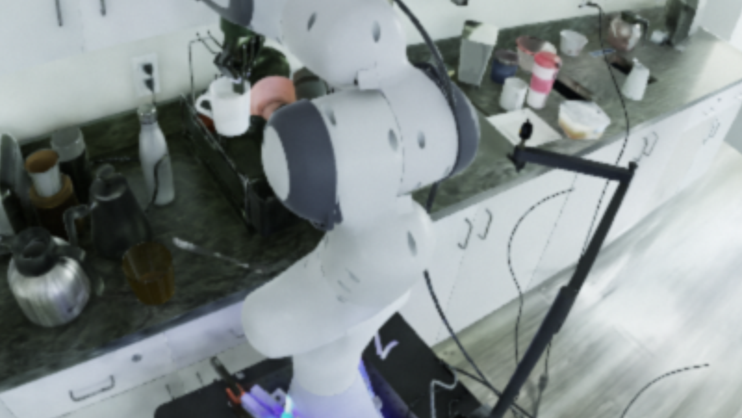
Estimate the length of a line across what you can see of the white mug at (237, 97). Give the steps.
Physical size ~ 9.3 cm
Opposite edges: (213, 122), (250, 85)
Size in pixels = sqrt((250 - 213)**2 + (122 - 85)**2) = 52 px
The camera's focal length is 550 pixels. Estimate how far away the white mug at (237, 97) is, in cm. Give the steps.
Depth = focal length * physical size / size in pixels = 550 * 9.3 / 52 = 98.4 cm
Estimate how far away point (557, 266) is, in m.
2.276
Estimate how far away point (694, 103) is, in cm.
221.5
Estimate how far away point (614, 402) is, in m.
1.900
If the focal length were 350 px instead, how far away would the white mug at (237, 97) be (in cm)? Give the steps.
Depth = focal length * physical size / size in pixels = 350 * 9.3 / 52 = 62.6 cm
